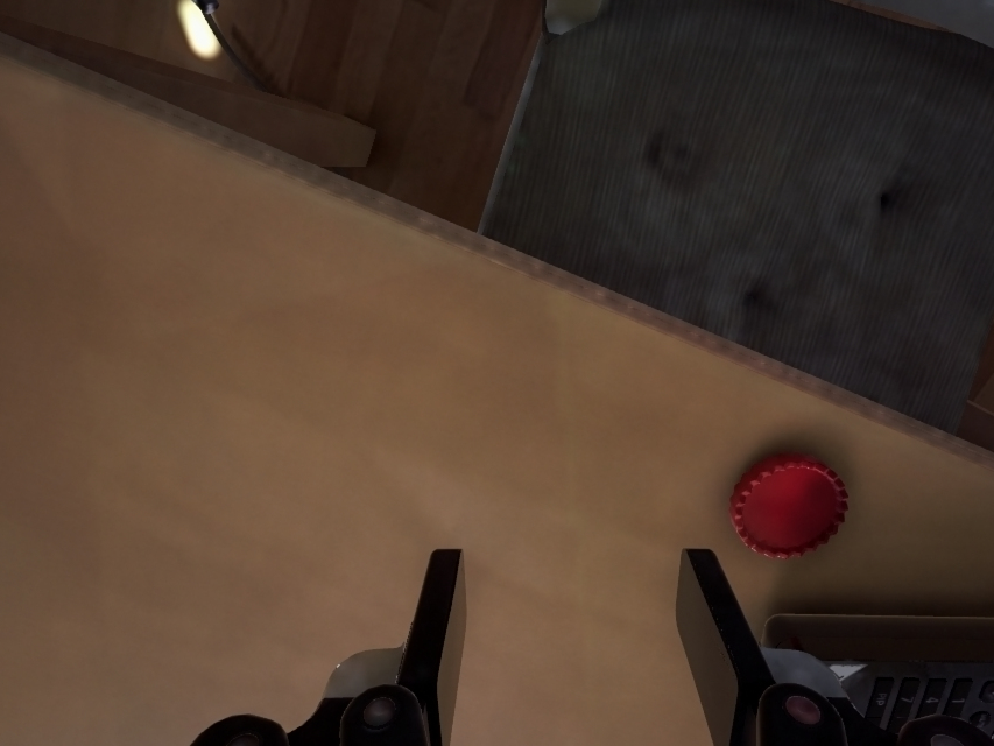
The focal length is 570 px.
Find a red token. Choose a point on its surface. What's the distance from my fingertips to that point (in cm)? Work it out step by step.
Where the fingertips would meet: at (570, 573), depth ≈ 13.5 cm
Red token: at (779, 516), depth ≈ 16.5 cm
Ahead = object depth - fingertip depth = 16.5 - 13.5 = 3.0 cm
Right of the fingertips ≈ 6.3 cm
Down from the fingertips ≈ -0.6 cm
Distance = √(ahead² + right² + down²) = √(3.0² + 6.3² + (-0.6)²) = 7.0 cm
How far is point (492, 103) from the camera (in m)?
0.805
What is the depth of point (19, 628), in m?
0.179
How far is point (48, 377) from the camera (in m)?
0.152
